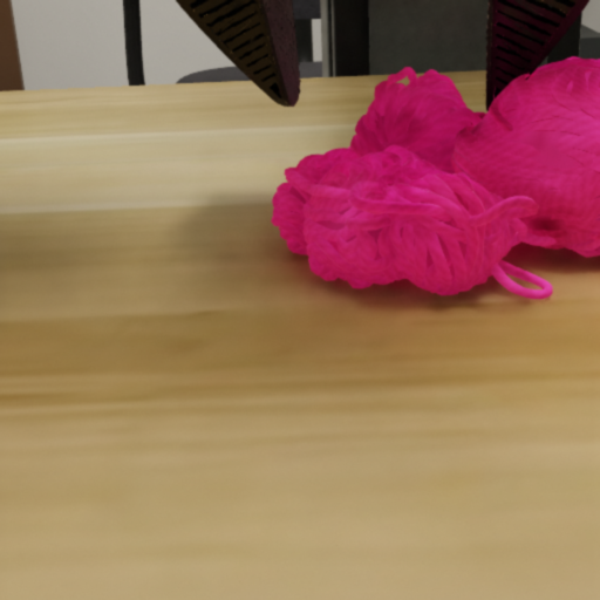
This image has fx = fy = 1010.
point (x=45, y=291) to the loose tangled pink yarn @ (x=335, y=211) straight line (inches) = 2.9
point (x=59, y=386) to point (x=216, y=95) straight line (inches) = 10.6
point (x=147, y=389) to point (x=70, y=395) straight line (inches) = 0.6
